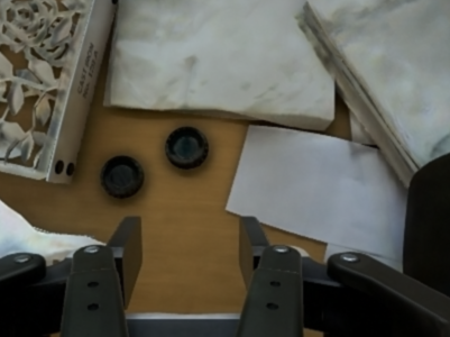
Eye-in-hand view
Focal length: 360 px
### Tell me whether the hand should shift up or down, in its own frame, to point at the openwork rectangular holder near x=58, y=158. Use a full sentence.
For pointing at the openwork rectangular holder near x=58, y=158, the required vertical shift in gripper coordinates is up.

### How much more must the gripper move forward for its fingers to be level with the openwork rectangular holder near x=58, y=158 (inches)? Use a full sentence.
Moving straight along its axis, the tool tip reaches the level of the openwork rectangular holder near x=58, y=158 after 3.4 in.

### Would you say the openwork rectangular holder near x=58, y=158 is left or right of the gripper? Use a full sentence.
Compared with the jaws, the openwork rectangular holder near x=58, y=158 is off to the left.

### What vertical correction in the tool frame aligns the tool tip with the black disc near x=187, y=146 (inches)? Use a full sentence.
The up/down offset of the black disc near x=187, y=146 from the tool axis, in the end effector's frame, is 1.1 in up.

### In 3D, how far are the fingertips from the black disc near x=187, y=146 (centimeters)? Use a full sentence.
The straight-line distance between the gripper tips and the black disc near x=187, y=146 is 11.6 cm.

